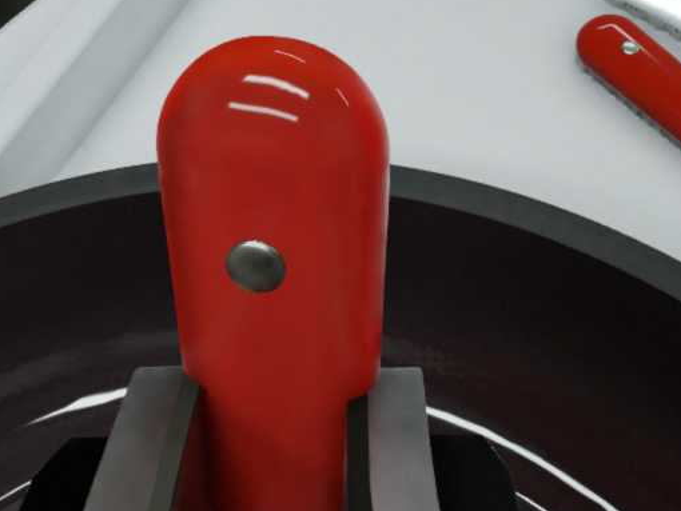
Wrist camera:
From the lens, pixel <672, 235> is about 262 millimetres away.
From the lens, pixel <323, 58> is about 74 millimetres away.
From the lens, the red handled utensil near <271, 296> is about 80 millimetres away.
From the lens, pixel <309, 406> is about 86 millimetres away.
